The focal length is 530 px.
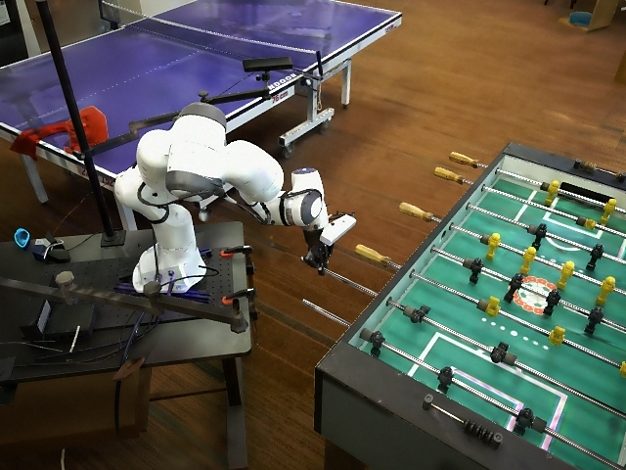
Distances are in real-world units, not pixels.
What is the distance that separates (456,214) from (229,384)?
105.6cm

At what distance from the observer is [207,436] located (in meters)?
2.107

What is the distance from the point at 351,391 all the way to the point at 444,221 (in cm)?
76.3

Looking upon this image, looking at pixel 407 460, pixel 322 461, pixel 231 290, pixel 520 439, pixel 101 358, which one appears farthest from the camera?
pixel 322 461

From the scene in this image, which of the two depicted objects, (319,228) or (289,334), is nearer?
(319,228)

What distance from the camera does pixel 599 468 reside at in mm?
1246

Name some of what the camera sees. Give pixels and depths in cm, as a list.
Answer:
- goalie rod [524, 415]: 123.9 cm
- foosball rod [555, 301]: 155.6 cm

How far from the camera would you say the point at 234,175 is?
1.141 meters

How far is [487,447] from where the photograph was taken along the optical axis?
1165mm

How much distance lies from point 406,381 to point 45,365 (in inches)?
38.23

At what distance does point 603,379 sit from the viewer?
1442 mm

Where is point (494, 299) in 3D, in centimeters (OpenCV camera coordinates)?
(51.2, 18.1, 148.1)

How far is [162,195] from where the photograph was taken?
1.401 metres

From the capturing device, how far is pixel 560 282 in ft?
5.560

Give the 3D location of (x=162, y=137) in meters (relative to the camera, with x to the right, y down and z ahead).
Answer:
(-0.332, -0.215, 1.162)

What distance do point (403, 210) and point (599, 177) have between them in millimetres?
795

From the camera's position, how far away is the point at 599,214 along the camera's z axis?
2.031 meters

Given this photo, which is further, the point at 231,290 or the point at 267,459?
the point at 267,459
